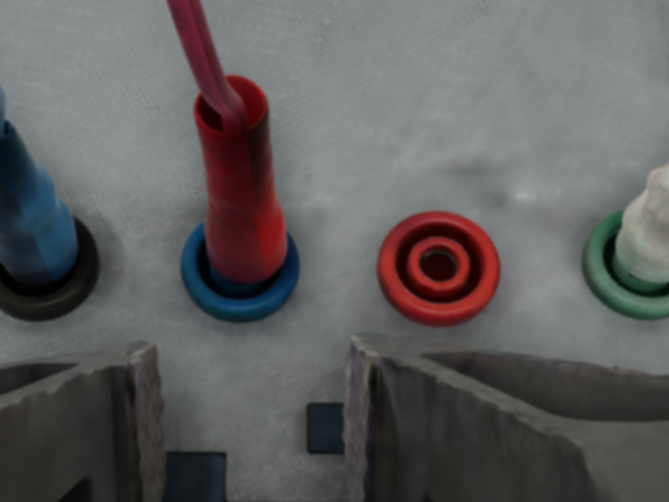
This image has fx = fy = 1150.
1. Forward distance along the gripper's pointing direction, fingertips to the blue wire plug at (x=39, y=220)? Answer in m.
Approx. 0.010 m.
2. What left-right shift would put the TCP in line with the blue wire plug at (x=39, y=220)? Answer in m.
From here, 0.022 m to the left.
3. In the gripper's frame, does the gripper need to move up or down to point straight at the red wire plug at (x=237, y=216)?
Shift up.
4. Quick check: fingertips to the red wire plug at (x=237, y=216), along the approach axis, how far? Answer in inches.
Roughly 0.3 in ahead of the tips.
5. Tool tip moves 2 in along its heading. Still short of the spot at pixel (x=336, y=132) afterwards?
No.
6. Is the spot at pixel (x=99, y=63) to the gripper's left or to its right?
Left, no doubt.
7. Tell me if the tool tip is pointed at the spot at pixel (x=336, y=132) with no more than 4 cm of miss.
Yes.
